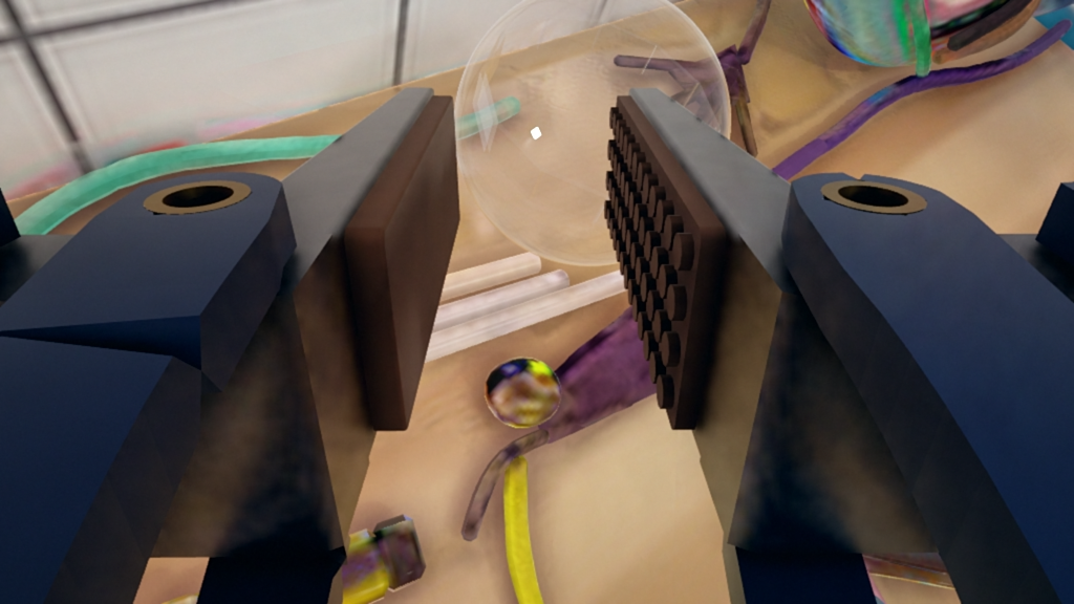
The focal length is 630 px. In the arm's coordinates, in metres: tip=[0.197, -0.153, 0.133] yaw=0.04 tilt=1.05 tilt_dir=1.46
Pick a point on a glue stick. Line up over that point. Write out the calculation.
Glue stick: at (454, 335)
Where the gripper would land: (444, 389)
Offset right in the image ≈ 0.001 m
Offset up in the image ≈ 0.013 m
Image right, in the arm's axes = (cos(yaw), sin(yaw)) = (cos(0.04), sin(0.04)) = (0.999, 0.040)
Image up, in the arm's axes = (-sin(yaw), cos(yaw)) = (-0.040, 0.999)
Move = offset right * image right + offset up * image up = 0.001 * (0.999, 0.040) + 0.013 * (-0.040, 0.999) = (0.000, 0.013) m
New position = tip + move = (0.197, -0.153) + (0.000, 0.013) = (0.197, -0.140) m
Length of the move = sqrt(0.000^2 + 0.013^2) = 0.013 m
Lined up already (within 0.02 m)? 0.013 < 0.02, so yes
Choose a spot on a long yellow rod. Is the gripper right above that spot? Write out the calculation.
Long yellow rod: at (515, 505)
Where the gripper would land: (444, 389)
Offset right in the image ≈ 0.019 m
Offset up in the image ≈ -0.033 m
Image right, in the arm's axes = (cos(yaw), sin(yaw)) = (cos(0.04), sin(0.04)) = (0.999, 0.040)
Image up, in the arm's axes = (-sin(yaw), cos(yaw)) = (-0.040, 0.999)
Move = offset right * image right + offset up * image up = 0.019 * (0.999, 0.040) + (-0.033) * (-0.040, 0.999) = (0.020, -0.032) m
New position = tip + move = (0.197, -0.153) + (0.020, -0.032) = (0.217, -0.185) m
Length of the move = sqrt(0.020^2 + (-0.032)^2) = 0.038 m
Lined up (within 0.02 m)? 0.038 >= 0.02, so no
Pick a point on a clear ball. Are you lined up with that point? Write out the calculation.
Clear ball: at (545, 249)
Where the gripper would land: (444, 389)
Offset right in the image ≈ 0.021 m
Offset up in the image ≈ 0.032 m
Image right, in the arm's axes = (cos(yaw), sin(yaw)) = (cos(0.04), sin(0.04)) = (0.999, 0.040)
Image up, in the arm's axes = (-sin(yaw), cos(yaw)) = (-0.040, 0.999)
Move = offset right * image right + offset up * image up = 0.021 * (0.999, 0.040) + 0.032 * (-0.040, 0.999) = (0.020, 0.033) m
New position = tip + move = (0.197, -0.153) + (0.020, 0.033) = (0.217, -0.120) m
Length of the move = sqrt(0.020^2 + 0.033^2) = 0.039 m
Lined up (within 0.02 m)? 0.039 >= 0.02, so no
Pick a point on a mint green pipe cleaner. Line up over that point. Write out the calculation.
Mint green pipe cleaner: at (52, 211)
Where the gripper would land: (444, 389)
Offset right in the image ≈ -0.108 m
Offset up in the image ≈ 0.037 m
Image right, in the arm's axes = (cos(yaw), sin(yaw)) = (cos(0.04), sin(0.04)) = (0.999, 0.040)
Image up, in the arm's axes = (-sin(yaw), cos(yaw)) = (-0.040, 0.999)
Move = offset right * image right + offset up * image up = -0.108 * (0.999, 0.040) + 0.037 * (-0.040, 0.999) = (-0.109, 0.033) m
New position = tip + move = (0.197, -0.153) + (-0.109, 0.033) = (0.088, -0.120) m
Length of the move = sqrt((-0.109)^2 + 0.033^2) = 0.114 m
Lined up already (within 0.02 m)? 0.114 >= 0.02, so no
